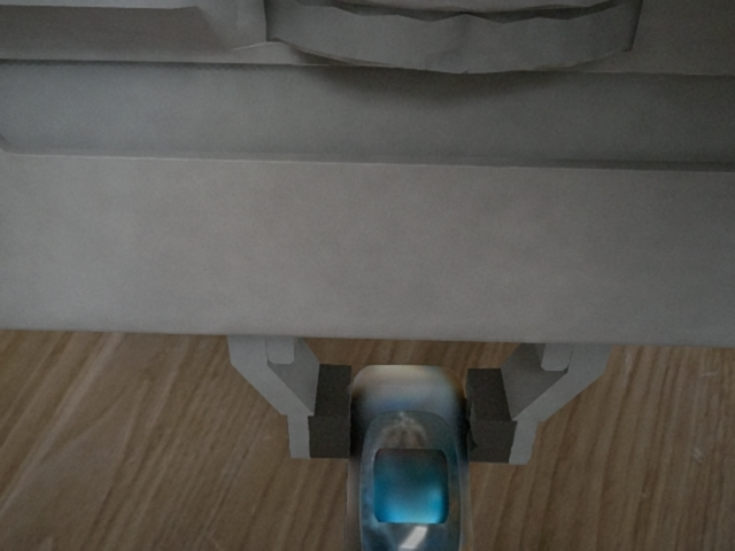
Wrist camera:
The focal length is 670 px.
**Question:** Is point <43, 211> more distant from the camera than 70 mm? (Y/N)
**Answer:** Y

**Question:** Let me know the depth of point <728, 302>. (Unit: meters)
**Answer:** about 0.123 m

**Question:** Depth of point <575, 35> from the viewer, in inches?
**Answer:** about 3.4 in

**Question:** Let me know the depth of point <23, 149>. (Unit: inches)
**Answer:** about 4.3 in

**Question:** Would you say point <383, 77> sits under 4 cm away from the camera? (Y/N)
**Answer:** N

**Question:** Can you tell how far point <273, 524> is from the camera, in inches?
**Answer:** about 10.5 in

